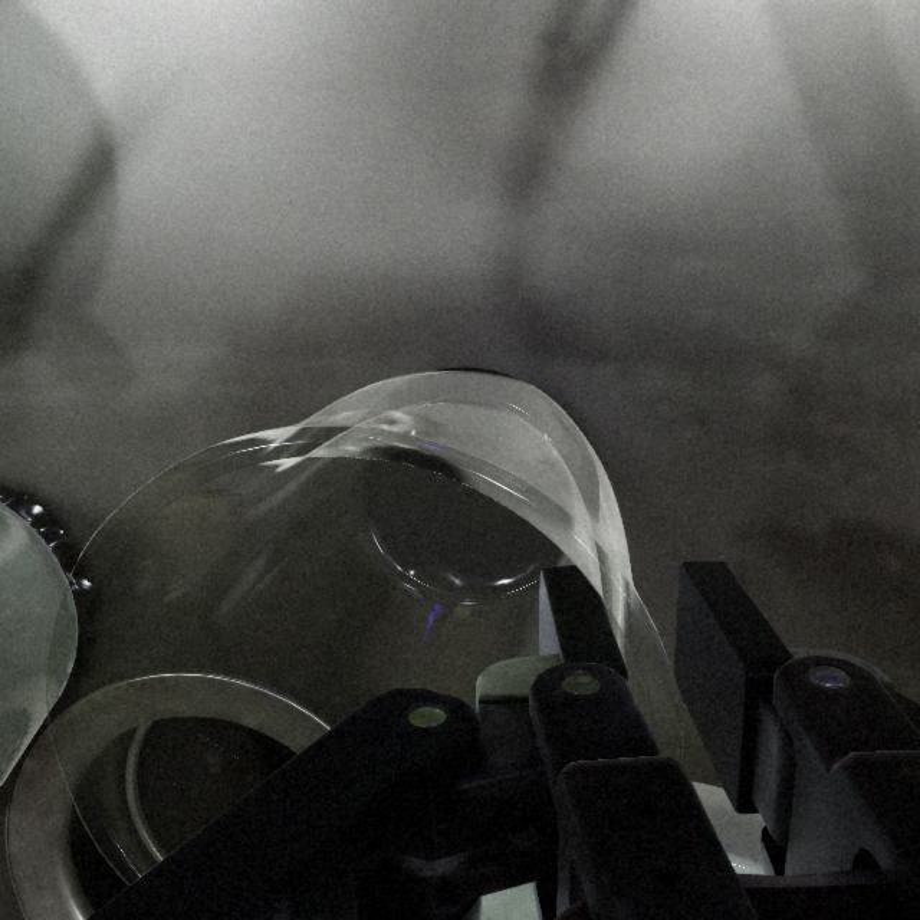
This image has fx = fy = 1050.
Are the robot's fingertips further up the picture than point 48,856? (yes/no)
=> Yes.
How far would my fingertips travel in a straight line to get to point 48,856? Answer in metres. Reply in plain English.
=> It's 0.211 m.
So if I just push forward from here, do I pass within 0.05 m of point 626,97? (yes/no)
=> no
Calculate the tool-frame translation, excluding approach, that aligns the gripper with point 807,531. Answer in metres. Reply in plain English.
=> Shift 0.055 m right and 0.011 m down.
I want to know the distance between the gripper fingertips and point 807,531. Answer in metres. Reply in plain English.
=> 0.091 m in a straight line.
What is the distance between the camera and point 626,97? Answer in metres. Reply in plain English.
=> Roughly 0.223 m.
